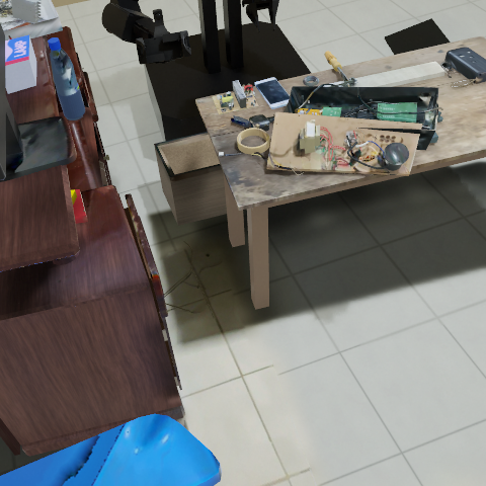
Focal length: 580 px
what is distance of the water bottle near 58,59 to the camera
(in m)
1.59 meters from the camera.
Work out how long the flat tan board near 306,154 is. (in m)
Looks like 0.35 meters.
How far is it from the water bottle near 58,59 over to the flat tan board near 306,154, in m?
The distance is about 0.72 meters.
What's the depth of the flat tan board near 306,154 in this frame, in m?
Roughly 1.46 meters.
